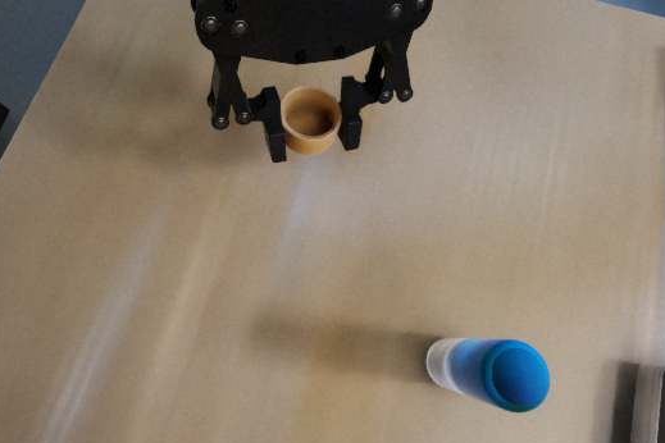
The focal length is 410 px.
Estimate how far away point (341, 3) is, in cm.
15.0
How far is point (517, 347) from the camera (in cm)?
15.3
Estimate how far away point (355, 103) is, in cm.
19.4
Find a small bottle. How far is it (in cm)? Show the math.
Pixel: (440, 370)
Edge pixels: (443, 386), (455, 338)
Apparent span = √((455 - 443)² + (386 - 338)²) = 49 px
Actual span ≈ 2.5 cm
Distance from the camera = focal length · actual span / apparent span = 410 · 2.5 / 49 = 20.9 cm
